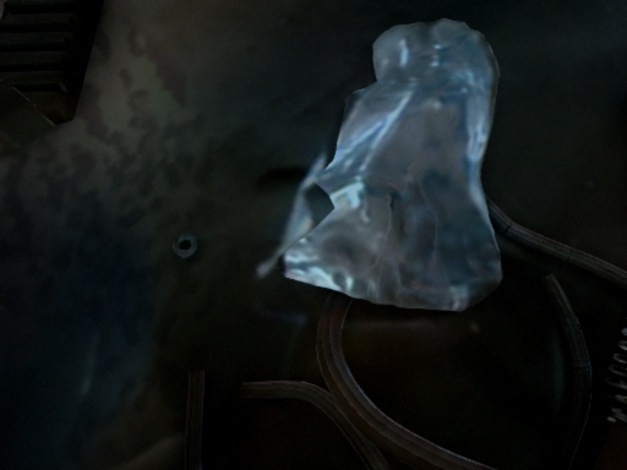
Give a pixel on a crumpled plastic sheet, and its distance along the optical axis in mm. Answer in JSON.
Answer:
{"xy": [436, 244], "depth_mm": 310}

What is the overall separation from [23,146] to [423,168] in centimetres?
28.2

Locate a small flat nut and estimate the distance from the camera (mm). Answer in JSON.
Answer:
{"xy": [192, 240], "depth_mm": 344}

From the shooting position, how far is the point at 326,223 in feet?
0.972

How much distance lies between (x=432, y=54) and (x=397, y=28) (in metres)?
0.040

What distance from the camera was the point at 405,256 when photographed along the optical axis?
0.292 m

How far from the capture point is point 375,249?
0.283 m

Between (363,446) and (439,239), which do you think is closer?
(363,446)

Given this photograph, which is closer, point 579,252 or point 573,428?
point 573,428

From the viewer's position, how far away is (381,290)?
11.08 inches

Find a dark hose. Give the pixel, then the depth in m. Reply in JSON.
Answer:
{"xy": [364, 444], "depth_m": 0.238}

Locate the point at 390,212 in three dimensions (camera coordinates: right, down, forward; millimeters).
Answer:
(41, -12, 289)

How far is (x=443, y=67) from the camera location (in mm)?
329

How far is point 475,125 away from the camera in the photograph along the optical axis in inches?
12.35

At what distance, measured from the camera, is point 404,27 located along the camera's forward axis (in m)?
0.363

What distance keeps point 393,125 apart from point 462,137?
40mm

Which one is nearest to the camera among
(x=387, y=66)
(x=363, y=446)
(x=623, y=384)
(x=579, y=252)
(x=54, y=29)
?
(x=363, y=446)

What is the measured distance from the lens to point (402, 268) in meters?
0.289

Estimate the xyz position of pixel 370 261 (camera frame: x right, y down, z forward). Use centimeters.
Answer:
(3.0, 1.4, 28.2)

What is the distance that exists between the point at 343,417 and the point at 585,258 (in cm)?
15.6
